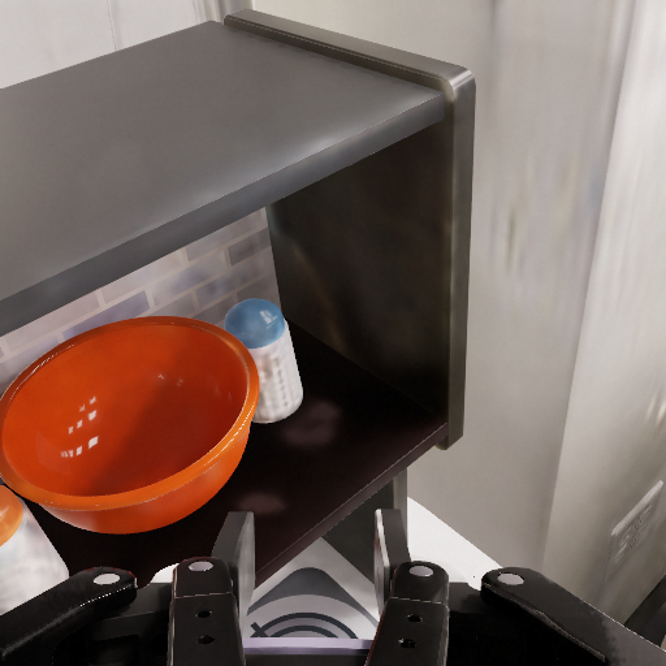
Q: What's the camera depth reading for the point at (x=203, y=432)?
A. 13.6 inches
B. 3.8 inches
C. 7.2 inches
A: A.
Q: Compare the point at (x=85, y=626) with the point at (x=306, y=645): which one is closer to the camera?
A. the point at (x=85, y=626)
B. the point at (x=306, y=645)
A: B.
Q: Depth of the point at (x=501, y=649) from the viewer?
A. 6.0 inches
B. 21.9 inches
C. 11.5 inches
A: A.
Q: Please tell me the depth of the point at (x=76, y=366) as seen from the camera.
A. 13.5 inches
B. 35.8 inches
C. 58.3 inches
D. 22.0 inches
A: A.
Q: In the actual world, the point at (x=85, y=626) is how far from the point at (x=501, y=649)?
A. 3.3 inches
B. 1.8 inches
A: A.
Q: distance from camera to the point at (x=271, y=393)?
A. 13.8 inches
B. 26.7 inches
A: A.
